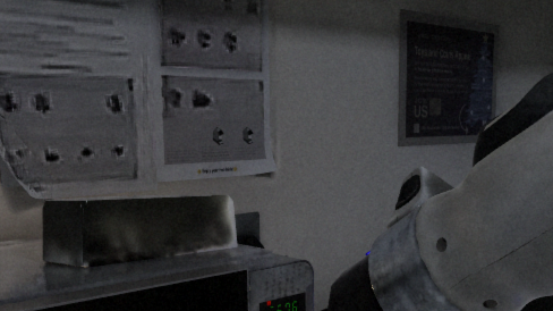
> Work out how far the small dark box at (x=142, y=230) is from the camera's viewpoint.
24.9 inches
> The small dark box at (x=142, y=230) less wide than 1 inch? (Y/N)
N
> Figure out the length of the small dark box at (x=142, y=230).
7.0 inches
